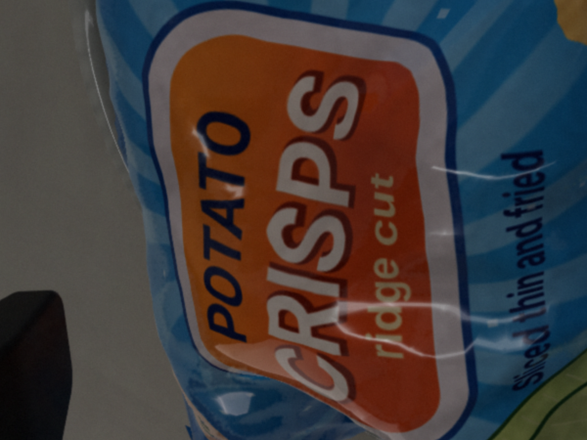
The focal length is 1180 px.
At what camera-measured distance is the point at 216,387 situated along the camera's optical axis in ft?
0.479

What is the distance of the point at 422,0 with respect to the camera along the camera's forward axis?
0.111 meters

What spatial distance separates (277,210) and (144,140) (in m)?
0.017

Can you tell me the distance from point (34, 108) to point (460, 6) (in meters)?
0.173

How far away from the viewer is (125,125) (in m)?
0.130

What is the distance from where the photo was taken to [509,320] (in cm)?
11.3

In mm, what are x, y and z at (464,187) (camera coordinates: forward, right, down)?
(104, 15, -3)

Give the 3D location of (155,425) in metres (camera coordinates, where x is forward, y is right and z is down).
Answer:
(0.304, -0.034, 0.052)

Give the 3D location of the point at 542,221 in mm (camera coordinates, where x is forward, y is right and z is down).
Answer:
(107, 23, 0)

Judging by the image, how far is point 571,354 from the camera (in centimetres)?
12.0

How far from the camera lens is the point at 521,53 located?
100 mm

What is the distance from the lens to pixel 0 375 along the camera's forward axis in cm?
9.5

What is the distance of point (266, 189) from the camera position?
12.1 cm

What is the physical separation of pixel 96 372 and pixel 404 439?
19.2 cm

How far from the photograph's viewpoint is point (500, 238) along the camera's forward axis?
107 mm
